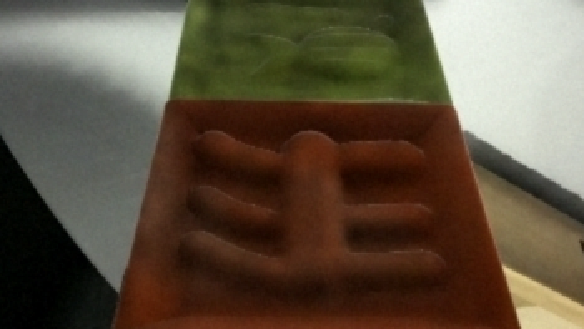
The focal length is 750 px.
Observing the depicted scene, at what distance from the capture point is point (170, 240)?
0.364 feet

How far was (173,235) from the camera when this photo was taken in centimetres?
11.2

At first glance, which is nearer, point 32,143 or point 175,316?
point 175,316

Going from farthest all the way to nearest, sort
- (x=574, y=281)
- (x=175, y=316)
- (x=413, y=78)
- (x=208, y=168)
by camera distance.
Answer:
1. (x=574, y=281)
2. (x=413, y=78)
3. (x=208, y=168)
4. (x=175, y=316)

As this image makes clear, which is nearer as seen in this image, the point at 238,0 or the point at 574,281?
the point at 238,0

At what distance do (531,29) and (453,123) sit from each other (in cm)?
13.3

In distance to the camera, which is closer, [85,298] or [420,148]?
[420,148]

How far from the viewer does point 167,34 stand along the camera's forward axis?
24.9cm

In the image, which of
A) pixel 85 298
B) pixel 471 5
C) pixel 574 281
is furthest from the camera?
pixel 85 298

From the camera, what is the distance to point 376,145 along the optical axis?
12.6 cm

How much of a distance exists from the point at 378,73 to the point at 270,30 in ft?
0.10

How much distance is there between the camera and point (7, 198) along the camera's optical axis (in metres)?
1.30

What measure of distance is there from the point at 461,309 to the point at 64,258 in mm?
1382

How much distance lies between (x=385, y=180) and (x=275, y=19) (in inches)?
2.38

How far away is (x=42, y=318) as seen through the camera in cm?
151.5

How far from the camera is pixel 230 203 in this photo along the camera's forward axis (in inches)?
4.55

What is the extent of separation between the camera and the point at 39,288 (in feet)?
4.78

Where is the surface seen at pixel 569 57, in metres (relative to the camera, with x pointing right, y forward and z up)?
(0.095, 0.255, 0.037)

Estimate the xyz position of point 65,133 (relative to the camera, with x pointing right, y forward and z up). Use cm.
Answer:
(-8.4, 27.6, 1.1)

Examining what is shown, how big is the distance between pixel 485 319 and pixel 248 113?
0.183 feet

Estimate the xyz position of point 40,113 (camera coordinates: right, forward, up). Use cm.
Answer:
(-9.1, 27.0, 1.8)

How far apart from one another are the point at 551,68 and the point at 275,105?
0.513 feet

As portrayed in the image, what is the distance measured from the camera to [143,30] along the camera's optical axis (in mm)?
248
